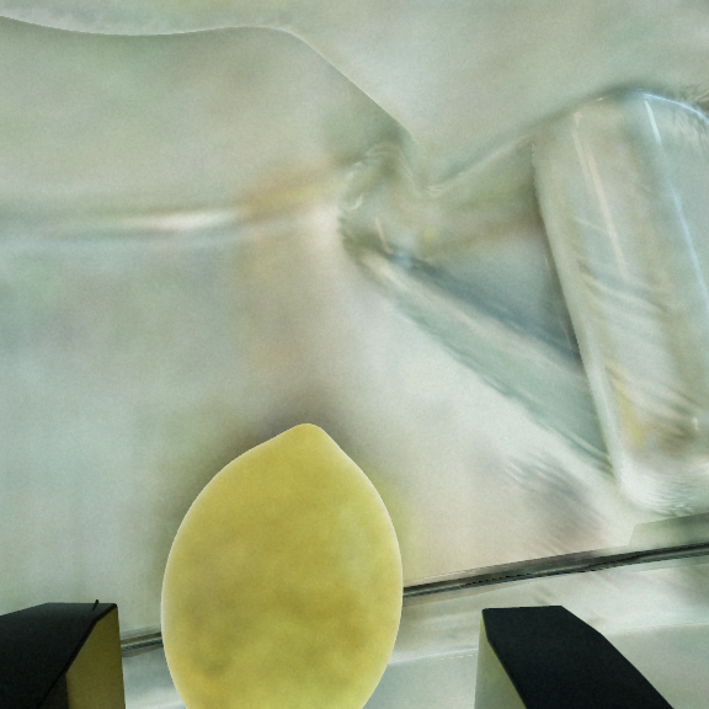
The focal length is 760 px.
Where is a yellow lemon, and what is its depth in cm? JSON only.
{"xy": [323, 570], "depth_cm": 11.4}
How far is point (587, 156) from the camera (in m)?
0.121
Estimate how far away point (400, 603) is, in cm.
12.6
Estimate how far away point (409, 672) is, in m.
0.160
